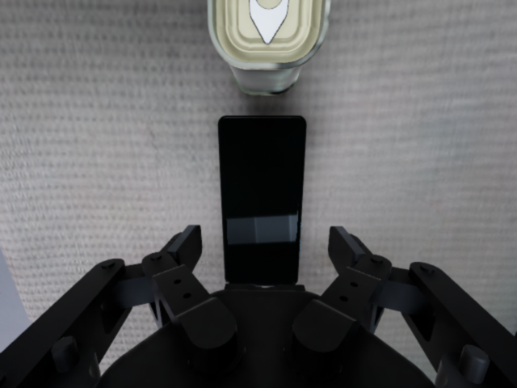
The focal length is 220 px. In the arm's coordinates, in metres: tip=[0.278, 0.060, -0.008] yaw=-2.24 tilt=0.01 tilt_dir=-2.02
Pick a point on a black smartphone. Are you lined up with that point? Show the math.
Black smartphone: pixel (261, 160)
Where the gripper would land: (264, 210)
Gap right in the image ≈ -0.003 m
Gap up in the image ≈ 0.045 m
Image right, in the arm's axes = (cos(yaw), sin(yaw)) = (cos(-2.24), sin(-2.24)) = (-0.620, -0.784)
Image up, in the arm's axes = (-sin(yaw), cos(yaw)) = (0.784, -0.620)
Move = gap right × image right + gap up × image up = -0.003 × (-0.620, -0.784) + 0.045 × (0.784, -0.620) = (0.037, -0.026) m
New position = tip + move = (0.278, 0.060) + (0.037, -0.026) = (0.315, 0.034) m
Distance to move = √(0.037² + (-0.026)²) = 0.045 m
Lined up (within 0.02 m)? 0.045 ≥ 0.02, so no
